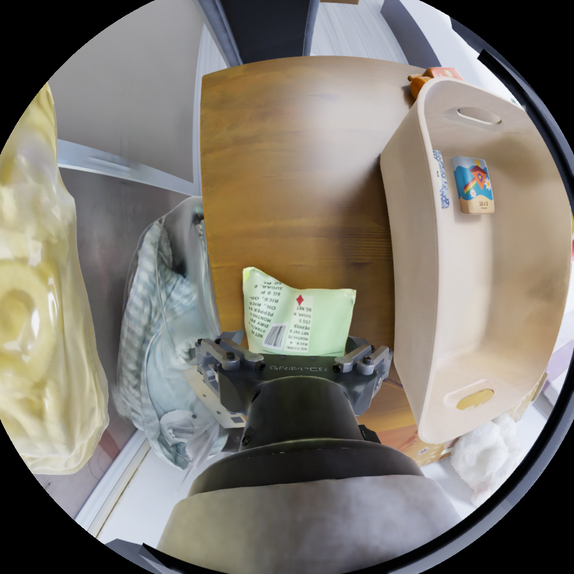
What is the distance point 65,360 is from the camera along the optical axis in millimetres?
112

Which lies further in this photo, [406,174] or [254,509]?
[406,174]

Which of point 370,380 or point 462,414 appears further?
point 462,414

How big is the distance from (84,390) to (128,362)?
0.653 feet

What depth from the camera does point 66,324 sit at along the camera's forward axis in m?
0.129

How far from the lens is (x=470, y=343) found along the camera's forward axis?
9.01 inches

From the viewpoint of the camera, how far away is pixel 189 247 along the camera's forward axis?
1.026ft

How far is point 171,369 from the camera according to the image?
1.096ft

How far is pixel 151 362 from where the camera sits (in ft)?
1.086

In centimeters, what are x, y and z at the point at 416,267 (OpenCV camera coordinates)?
(9.3, -1.4, 13.8)

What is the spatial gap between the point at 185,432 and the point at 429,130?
573mm

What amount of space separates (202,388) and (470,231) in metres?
0.469

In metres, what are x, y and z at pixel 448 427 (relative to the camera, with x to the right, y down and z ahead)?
(0.162, 0.141, 0.143)

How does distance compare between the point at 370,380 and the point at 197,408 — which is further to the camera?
the point at 197,408

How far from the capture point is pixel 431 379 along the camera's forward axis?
0.371ft

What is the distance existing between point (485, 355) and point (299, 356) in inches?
11.28

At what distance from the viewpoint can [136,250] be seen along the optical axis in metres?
0.371
